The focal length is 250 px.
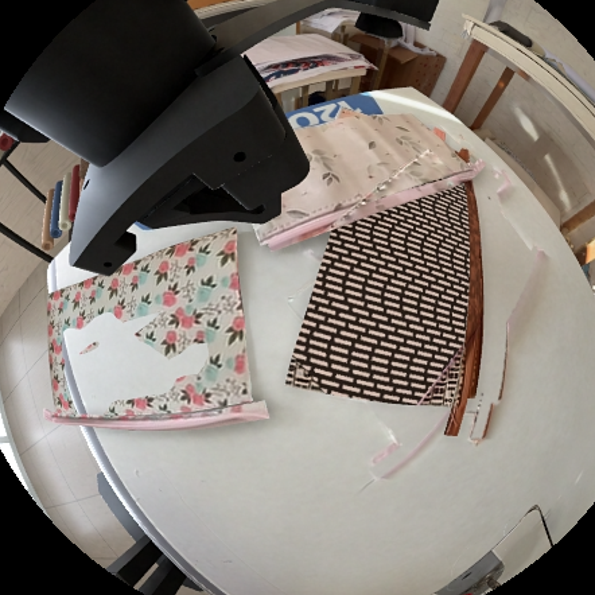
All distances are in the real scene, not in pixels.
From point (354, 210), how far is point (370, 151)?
7.2cm

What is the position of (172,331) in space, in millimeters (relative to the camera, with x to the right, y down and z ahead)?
(-83, 24, 148)

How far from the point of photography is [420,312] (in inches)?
5.74

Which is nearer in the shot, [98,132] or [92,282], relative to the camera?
[98,132]

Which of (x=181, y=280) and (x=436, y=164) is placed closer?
(x=181, y=280)

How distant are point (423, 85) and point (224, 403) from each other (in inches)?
75.75

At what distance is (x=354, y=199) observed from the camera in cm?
16.4

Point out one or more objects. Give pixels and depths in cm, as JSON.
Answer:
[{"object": "floral fabric", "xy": [159, 279], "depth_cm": 15.6}, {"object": "brown patterned fabric", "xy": [411, 312], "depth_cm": 14.6}, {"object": "pale fabric", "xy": [349, 156], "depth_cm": 17.7}]

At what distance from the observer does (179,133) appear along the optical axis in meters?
0.035

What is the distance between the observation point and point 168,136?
1.43 inches

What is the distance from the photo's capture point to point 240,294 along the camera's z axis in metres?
0.152

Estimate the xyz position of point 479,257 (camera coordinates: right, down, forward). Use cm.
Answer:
(14.3, -2.9, 15.4)

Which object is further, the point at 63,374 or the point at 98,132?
the point at 63,374

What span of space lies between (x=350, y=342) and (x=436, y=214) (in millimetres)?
123

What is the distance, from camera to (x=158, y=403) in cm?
13.6

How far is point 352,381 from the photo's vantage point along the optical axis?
0.137m

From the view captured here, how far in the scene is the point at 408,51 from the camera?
788 millimetres

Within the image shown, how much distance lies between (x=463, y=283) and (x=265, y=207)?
14.5cm
